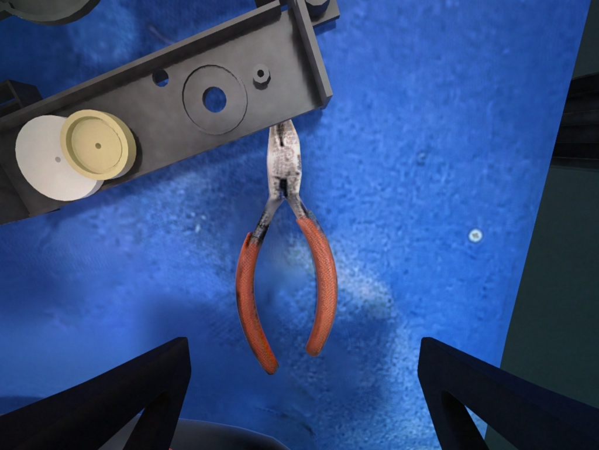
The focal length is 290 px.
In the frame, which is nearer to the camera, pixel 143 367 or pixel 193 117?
pixel 143 367

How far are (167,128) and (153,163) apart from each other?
0.56 inches

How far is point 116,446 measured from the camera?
13.2 cm

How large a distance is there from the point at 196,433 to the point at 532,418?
0.149 metres

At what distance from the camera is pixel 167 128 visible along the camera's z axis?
106mm

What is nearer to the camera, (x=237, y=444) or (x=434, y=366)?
(x=434, y=366)

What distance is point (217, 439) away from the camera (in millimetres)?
142

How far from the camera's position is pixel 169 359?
7.7cm

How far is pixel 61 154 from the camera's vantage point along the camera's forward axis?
104 millimetres

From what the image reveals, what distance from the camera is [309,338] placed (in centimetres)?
14.8

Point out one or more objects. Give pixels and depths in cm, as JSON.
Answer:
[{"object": "red handled pliers", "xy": [288, 139], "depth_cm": 11.8}]

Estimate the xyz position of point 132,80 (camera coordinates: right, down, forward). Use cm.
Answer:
(-5.9, -5.1, 10.2)

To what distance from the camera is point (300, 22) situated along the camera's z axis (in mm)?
88

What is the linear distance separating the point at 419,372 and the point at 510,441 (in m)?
0.038

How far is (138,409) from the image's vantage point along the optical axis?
6.3 cm

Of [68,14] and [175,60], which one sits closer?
[68,14]

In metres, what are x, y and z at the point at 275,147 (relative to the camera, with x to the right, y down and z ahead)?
(-0.010, -0.032, 0.119)
